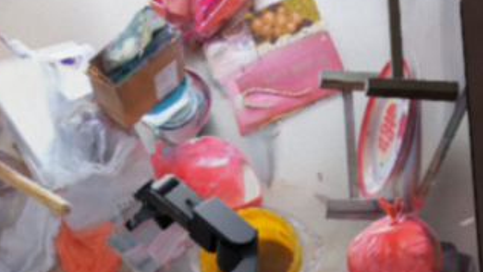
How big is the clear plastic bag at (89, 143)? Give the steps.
True span ≈ 21.7 cm
Endpoints: (56, 152), (129, 134)
Span in the image = sqrt((129 - 56)^2 + (152 - 134)^2) = 75 px
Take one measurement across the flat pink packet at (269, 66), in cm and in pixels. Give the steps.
True span ≈ 34.8 cm
Endpoints: (226, 85), (331, 40)
Span in the image = sqrt((331 - 226)^2 + (85 - 40)^2) = 114 px
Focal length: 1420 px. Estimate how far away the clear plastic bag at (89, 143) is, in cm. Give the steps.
Depth = focal length * true span / span in the image = 1420 * 21.7 / 75 = 410.9 cm
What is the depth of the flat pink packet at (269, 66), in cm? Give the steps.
Depth = focal length * true span / span in the image = 1420 * 34.8 / 114 = 433.5 cm
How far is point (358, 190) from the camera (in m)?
3.837
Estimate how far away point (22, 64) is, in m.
4.134
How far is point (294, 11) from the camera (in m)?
4.359
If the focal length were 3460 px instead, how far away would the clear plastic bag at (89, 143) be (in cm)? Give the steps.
Depth = focal length * true span / span in the image = 3460 * 21.7 / 75 = 1001.1 cm
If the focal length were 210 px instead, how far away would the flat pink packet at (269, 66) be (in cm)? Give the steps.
Depth = focal length * true span / span in the image = 210 * 34.8 / 114 = 64.1 cm
